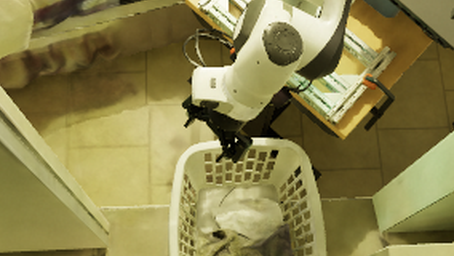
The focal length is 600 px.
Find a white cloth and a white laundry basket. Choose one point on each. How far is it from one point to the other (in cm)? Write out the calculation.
White cloth: pixel (259, 218), depth ~ 189.5 cm
White laundry basket: pixel (202, 220), depth ~ 192.5 cm
Offset across the image ~ 18.3 cm
Depth offset = 192.5 - 189.5 = 3.0 cm
Straight-line distance = sqrt(offset across the image**2 + depth offset**2) = sqrt(18.3**2 + 3.0**2) = 18.5 cm
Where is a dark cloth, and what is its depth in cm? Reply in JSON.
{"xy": [269, 248], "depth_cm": 184.6}
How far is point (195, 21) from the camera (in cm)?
230.7
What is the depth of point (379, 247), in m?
1.955
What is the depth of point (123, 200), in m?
2.315
